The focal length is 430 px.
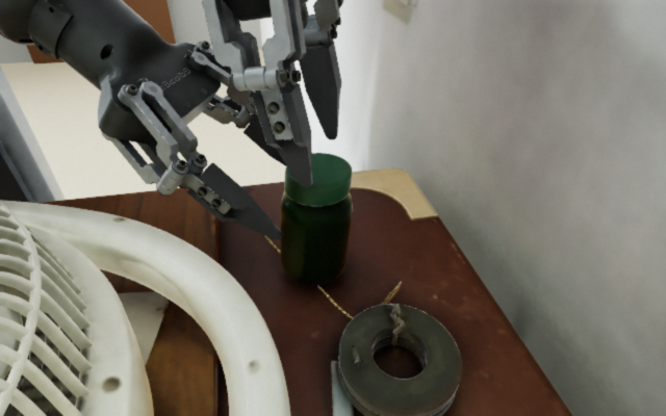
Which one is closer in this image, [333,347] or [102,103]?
[102,103]

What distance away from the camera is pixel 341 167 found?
0.27 m

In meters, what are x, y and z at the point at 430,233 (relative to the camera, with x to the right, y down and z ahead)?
(0.079, 0.021, 0.348)

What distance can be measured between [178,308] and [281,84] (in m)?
0.16

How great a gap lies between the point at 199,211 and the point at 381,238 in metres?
0.15

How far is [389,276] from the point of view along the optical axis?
1.020 feet

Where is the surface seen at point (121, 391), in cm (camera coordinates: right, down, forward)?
(-7.4, 6.4, 15.0)

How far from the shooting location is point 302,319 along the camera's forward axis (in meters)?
0.28

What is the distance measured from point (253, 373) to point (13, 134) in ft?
1.62

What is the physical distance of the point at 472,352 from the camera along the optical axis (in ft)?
0.86

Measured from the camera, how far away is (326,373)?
0.819 ft

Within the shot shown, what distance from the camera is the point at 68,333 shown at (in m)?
0.15

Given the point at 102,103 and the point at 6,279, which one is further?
the point at 102,103

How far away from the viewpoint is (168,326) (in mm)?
261

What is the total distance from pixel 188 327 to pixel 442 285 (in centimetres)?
17.2

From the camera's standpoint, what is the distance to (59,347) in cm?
14.2

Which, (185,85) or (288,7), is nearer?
(288,7)
